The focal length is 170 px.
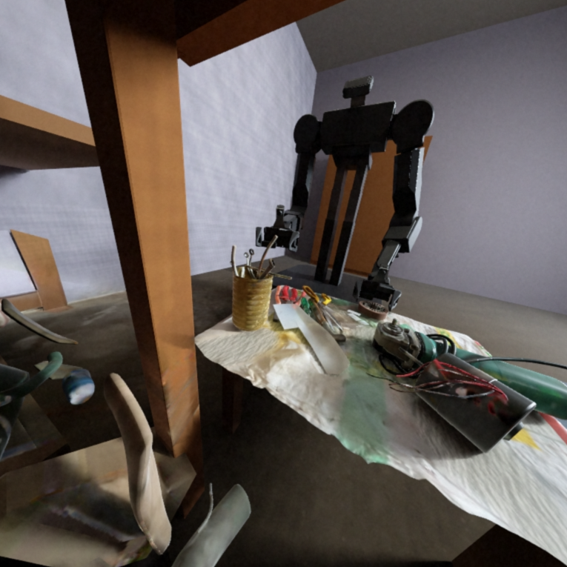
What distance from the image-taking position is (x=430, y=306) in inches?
60.52

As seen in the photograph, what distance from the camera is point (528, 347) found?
1073 millimetres

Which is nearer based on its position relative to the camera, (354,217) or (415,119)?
(415,119)

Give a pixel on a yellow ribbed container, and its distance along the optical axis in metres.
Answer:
(253, 307), 0.382 metres

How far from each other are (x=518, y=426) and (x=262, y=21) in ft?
1.574

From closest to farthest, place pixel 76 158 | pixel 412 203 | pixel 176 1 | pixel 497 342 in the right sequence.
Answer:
pixel 176 1, pixel 76 158, pixel 412 203, pixel 497 342

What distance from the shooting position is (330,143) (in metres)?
0.717

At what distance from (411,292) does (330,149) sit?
5.789 ft

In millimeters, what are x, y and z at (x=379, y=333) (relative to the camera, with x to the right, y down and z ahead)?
(214, 110, 379)

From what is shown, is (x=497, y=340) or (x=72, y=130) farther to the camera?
(x=497, y=340)

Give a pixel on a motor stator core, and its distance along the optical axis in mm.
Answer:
(383, 312), 552 mm

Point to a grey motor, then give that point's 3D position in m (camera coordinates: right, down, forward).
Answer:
[482, 429], at (0.246, 0.179, 0.211)

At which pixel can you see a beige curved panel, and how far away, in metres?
[131,430], 0.137 metres

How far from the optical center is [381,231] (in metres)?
2.019

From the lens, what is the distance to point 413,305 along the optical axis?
1.507m

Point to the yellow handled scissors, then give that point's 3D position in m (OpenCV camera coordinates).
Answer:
[326,314], at (0.131, 0.091, 0.512)

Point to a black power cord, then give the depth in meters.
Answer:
(522,359), 0.319 meters

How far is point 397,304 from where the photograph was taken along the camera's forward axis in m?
1.493

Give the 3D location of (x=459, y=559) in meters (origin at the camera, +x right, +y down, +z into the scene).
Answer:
(0.322, 0.500, 0.312)

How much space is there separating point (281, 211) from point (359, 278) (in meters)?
0.867

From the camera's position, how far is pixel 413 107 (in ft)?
1.844

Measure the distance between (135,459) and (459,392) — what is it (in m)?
0.368

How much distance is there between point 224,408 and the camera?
45.2 cm
